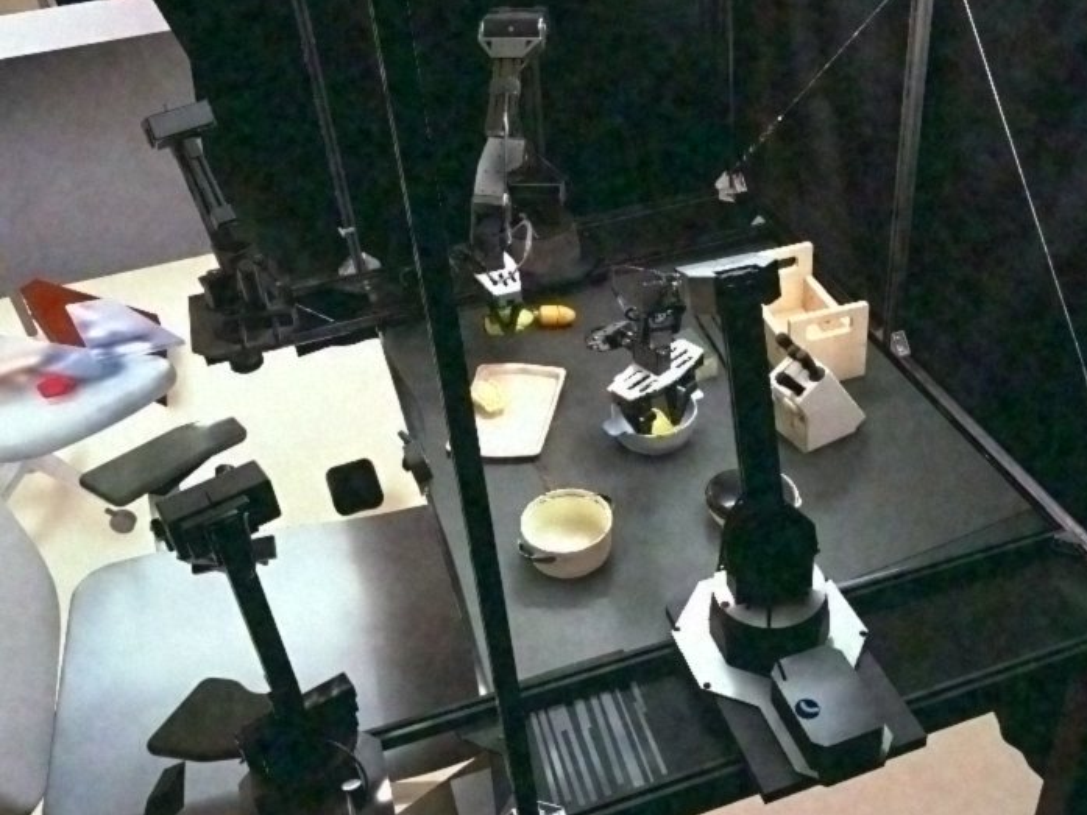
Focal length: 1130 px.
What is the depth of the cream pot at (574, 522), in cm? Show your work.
Real span ≈ 11.5 cm
Edges: (521, 528), (611, 537)
Apparent span = √((611 - 521)² + (537 - 528)²) = 90 px
Distance = focal length · real span / apparent span = 1130 · 11.5 / 90 = 144.4 cm
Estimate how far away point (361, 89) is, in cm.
189.3
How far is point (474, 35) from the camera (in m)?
2.015
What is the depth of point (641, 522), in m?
1.499
